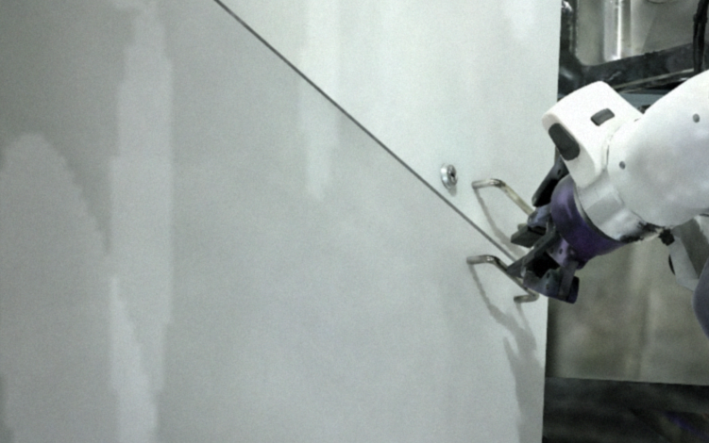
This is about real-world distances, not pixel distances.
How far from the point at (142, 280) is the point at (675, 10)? 155.5 cm or so.
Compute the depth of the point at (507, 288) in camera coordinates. Looks like 110.8 cm.
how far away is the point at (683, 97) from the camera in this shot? Approximately 75.4 cm.
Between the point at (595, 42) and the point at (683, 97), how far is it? Straight line: 127.1 cm.
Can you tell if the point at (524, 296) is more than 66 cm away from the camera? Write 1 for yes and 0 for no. 1
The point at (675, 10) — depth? The camera is 200.4 cm from the point at (675, 10).
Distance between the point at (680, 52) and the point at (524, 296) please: Somewhere around 83.3 cm.
